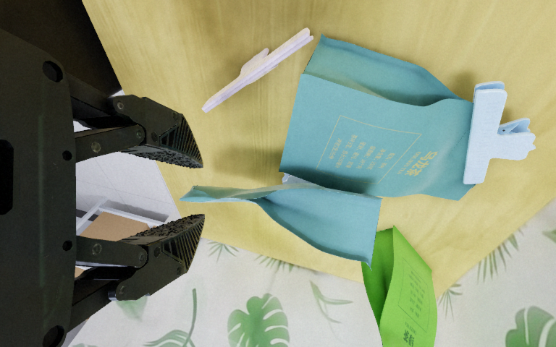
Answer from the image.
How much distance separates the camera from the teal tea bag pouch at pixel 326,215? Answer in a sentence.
The teal tea bag pouch at pixel 326,215 sits about 25.4cm away.
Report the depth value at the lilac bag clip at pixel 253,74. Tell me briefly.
Maybe 25.4cm.
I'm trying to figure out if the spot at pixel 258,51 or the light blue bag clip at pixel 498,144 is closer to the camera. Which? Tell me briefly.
Should be the light blue bag clip at pixel 498,144.
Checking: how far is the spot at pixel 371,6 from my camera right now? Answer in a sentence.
It's roughly 22.5cm from the lens.
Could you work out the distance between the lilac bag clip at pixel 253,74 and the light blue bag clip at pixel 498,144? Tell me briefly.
About 24.3cm.
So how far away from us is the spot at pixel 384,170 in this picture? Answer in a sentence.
The spot at pixel 384,170 sits about 26.5cm away.
